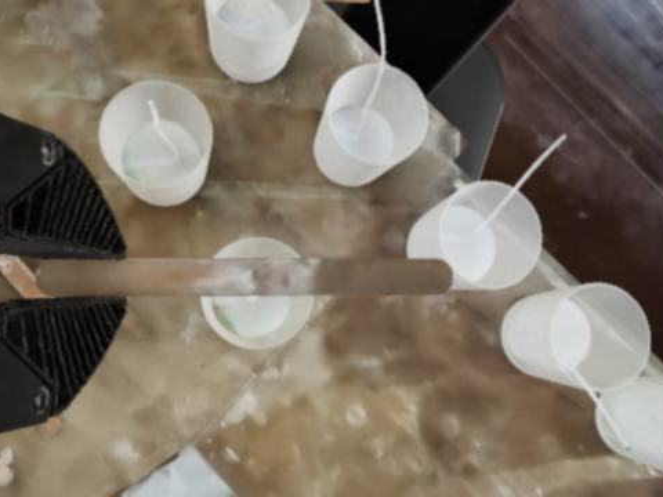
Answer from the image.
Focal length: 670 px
Operator: In terms of depth, which comes first from the camera: the spot at <72, 376> or the spot at <7, 177>?
Robot: The spot at <7, 177> sits closer.
Operator: What margin of depth does the spot at <439, 36> have over the spot at <50, 137>?
Robot: 56.1 centimeters behind.
Operator: What's the straight distance from the spot at <60, 315> over to the spot at <82, 318>?
Robot: About 1.1 centimeters, straight-line.
Operator: Find the distance between the spot at <318, 267> and the camera.
Robot: Somewhere near 19.8 centimeters.
